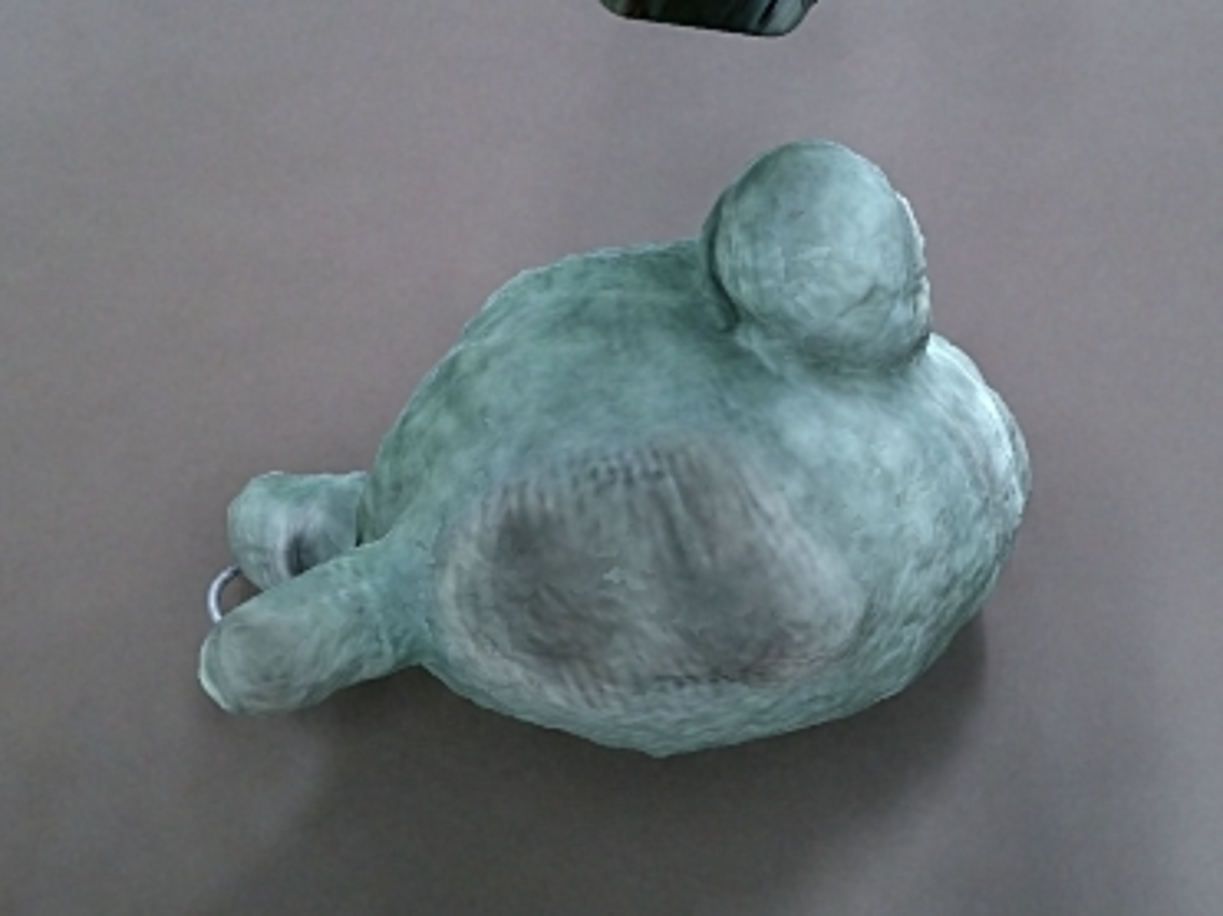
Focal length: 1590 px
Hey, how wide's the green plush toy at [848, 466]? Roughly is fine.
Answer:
Approx. 0.07 meters
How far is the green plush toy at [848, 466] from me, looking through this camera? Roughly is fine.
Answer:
Approx. 0.20 meters
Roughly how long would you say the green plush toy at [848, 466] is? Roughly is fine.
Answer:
Approx. 0.11 meters
